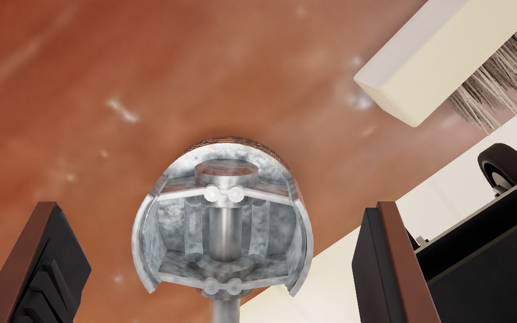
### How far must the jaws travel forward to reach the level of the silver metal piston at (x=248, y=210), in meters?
0.021

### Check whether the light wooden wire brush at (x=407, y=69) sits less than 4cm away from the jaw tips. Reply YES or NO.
NO

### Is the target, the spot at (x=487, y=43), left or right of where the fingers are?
right

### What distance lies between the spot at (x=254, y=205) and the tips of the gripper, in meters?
0.021

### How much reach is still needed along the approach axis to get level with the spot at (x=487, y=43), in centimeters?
3.5

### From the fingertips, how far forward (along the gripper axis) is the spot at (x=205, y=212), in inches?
0.8

